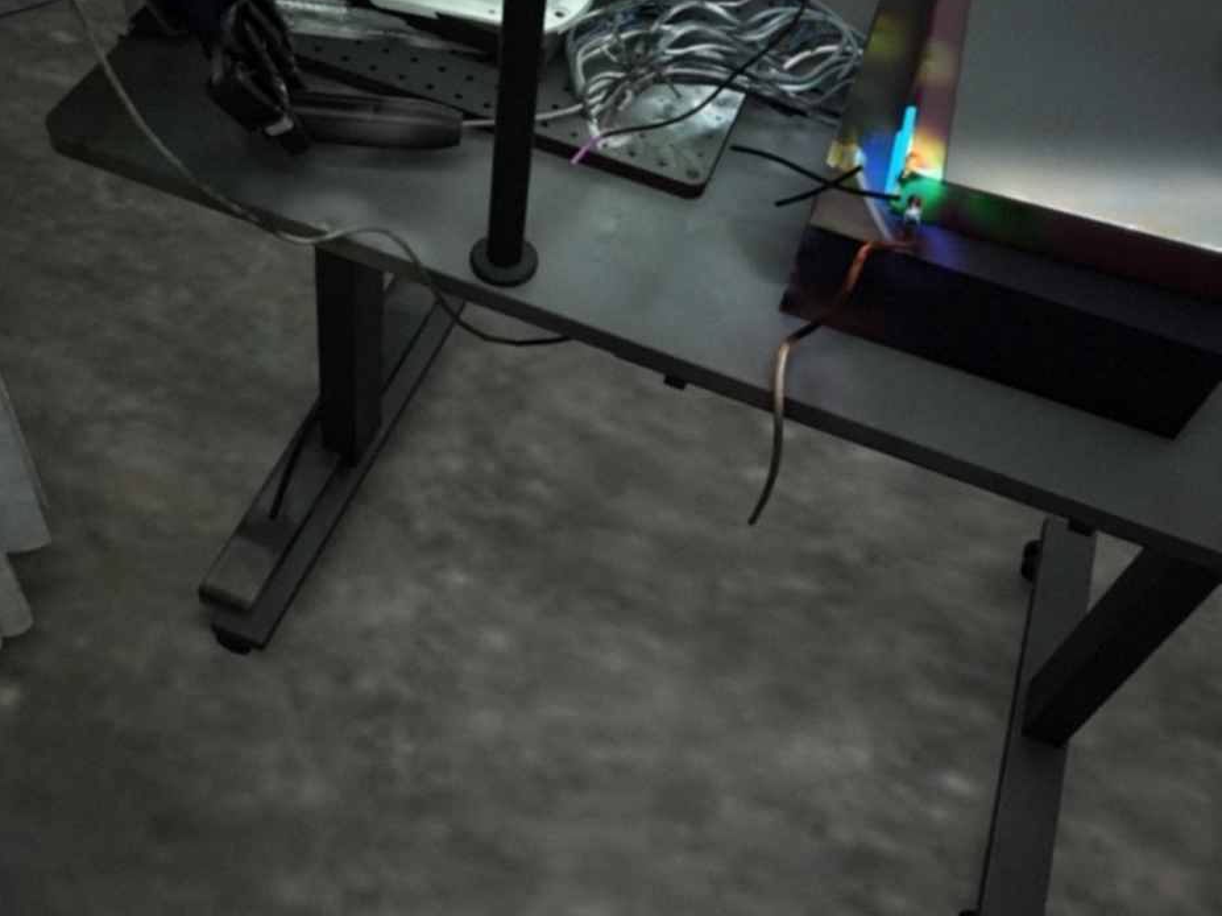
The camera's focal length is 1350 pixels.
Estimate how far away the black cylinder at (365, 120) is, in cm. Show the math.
True size ≈ 3.8 cm
Edge pixels: (361, 147), (369, 96)
Size in the image = √((369 − 361)² + (147 − 96)²) = 52 px
Distance from the camera = focal length × true size ÷ size in the image = 1350 × 3.8 ÷ 52 = 98.7 cm
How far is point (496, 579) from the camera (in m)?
1.777
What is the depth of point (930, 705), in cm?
174.5
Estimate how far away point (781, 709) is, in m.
1.714
